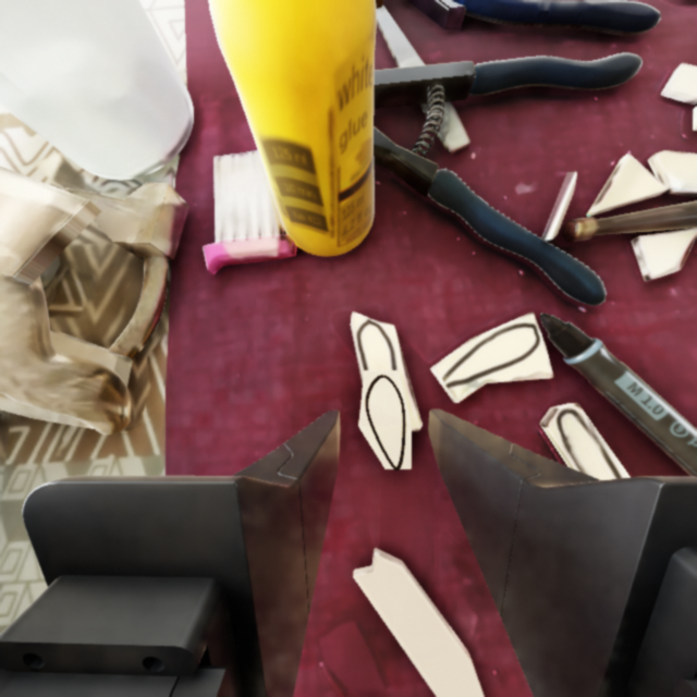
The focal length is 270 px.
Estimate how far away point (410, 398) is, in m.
0.125
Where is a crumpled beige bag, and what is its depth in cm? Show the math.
Pixel: (145, 227)
Edge pixels: (71, 424), (94, 194)
Apparent span = sqrt((94 - 71)**2 + (424 - 194)**2) = 231 px
Actual span ~ 10.8 cm
Depth = focal length * actual span / apparent span = 270 * 10.8 / 231 = 12.6 cm
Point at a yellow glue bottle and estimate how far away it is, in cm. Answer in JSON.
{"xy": [295, 73], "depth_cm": 6.3}
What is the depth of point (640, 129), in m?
0.150
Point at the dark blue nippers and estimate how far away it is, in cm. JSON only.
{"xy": [574, 278], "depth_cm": 12.5}
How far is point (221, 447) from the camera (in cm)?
13.1
